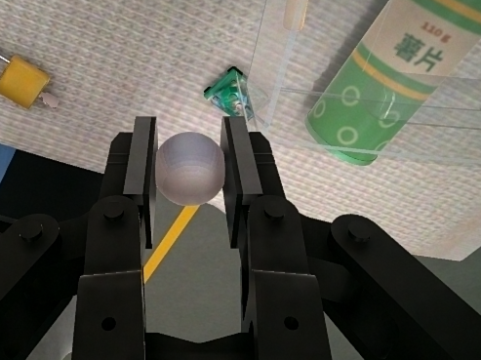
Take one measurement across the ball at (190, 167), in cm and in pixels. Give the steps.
Physical span ≈ 2.3 cm
Edge pixels: (190, 131), (190, 206)
Span in pixels = 206 − 131 = 75 px
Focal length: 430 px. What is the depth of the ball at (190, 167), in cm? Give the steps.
Depth = focal length × physical span / span in pixels = 430 × 2.3 / 75 = 13.2 cm
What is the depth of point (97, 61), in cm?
36.9
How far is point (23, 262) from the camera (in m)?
0.09
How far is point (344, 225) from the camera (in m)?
0.10
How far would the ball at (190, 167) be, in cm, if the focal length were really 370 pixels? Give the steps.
Depth = focal length × physical span / span in pixels = 370 × 2.3 / 75 = 11.3 cm
